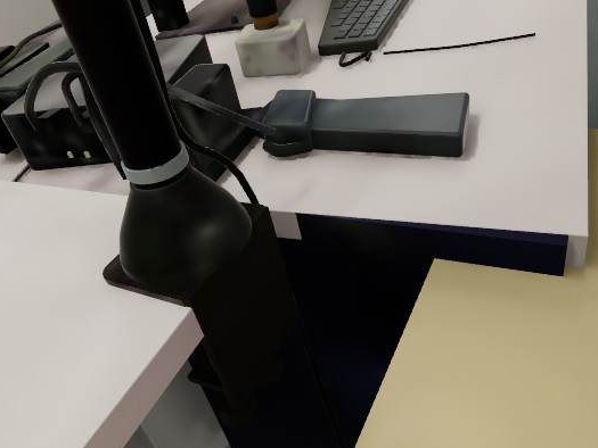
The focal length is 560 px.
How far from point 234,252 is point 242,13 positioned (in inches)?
22.19

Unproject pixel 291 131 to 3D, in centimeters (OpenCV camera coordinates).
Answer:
(-0.6, -7.1, 43.2)

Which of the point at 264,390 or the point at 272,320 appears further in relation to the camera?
the point at 264,390

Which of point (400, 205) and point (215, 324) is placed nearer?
point (215, 324)

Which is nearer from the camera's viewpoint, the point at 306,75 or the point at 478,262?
the point at 478,262

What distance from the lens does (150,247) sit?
274 millimetres

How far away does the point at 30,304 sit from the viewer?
29.8 centimetres

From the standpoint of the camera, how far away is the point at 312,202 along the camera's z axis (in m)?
0.386

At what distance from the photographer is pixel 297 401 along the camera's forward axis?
543mm

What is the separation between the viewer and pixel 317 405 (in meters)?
0.531

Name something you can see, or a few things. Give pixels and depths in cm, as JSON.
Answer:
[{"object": "dark elongated block", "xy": [400, 126], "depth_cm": 40.5}, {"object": "keyboard", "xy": [358, 21], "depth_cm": 63.1}]

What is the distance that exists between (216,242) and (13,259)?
13.8cm

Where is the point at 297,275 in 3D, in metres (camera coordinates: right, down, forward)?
(-0.001, 0.039, 0.423)

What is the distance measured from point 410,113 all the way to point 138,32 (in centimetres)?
23.4

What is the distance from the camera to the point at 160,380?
25.6 cm

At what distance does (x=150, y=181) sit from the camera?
0.873 feet

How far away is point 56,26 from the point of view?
24.56 inches

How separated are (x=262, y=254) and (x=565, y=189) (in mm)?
192
